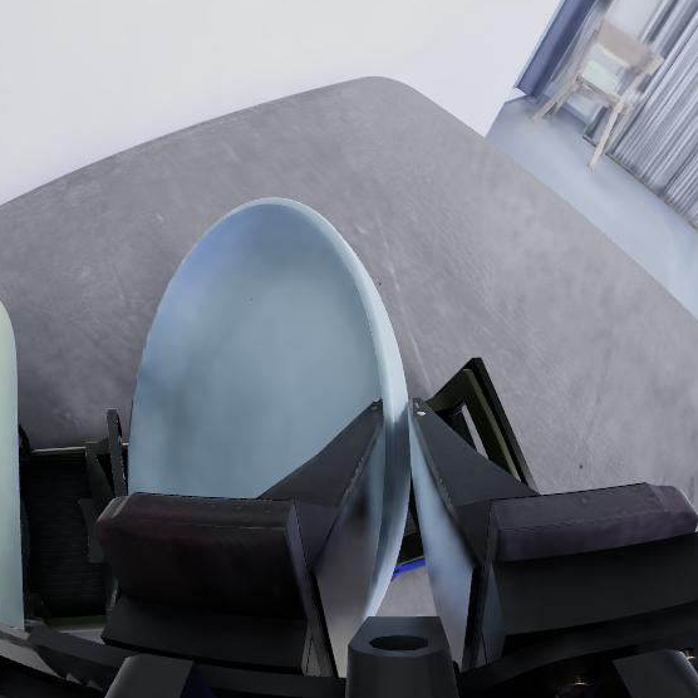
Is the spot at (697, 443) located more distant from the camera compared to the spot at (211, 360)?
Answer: yes
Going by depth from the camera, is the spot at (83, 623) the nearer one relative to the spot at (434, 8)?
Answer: yes
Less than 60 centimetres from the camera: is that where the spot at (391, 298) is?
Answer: yes
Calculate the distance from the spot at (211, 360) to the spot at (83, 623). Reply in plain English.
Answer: The real-world distance between the spot at (211, 360) and the spot at (83, 623) is approximately 16.7 centimetres.
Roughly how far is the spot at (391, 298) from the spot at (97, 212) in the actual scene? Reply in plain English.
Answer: The distance from the spot at (391, 298) to the spot at (97, 212) is 27.6 centimetres.
